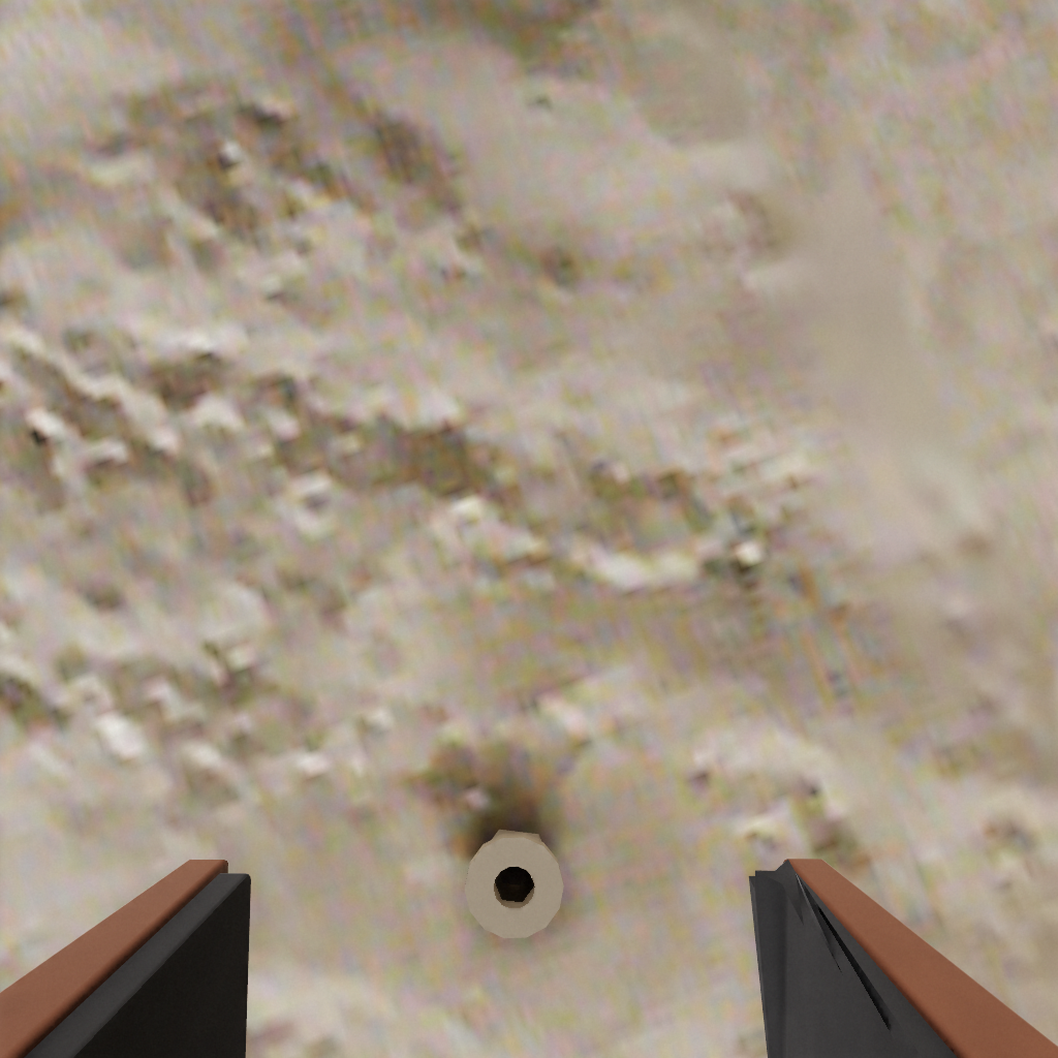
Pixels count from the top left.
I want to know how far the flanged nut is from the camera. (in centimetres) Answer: 9.8 cm
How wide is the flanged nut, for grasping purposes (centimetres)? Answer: 1.4 cm
